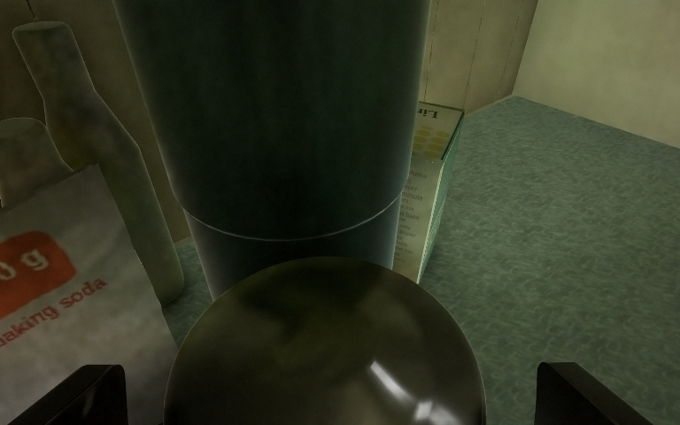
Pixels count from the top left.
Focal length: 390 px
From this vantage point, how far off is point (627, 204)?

Close to 35.3 centimetres.

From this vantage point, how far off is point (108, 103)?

Close to 23.4 centimetres.

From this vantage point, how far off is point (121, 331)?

Close to 15.9 centimetres.

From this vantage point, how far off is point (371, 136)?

Close to 10.2 centimetres.

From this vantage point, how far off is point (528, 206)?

Close to 35.0 centimetres.

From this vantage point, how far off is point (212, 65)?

Close to 8.4 centimetres.

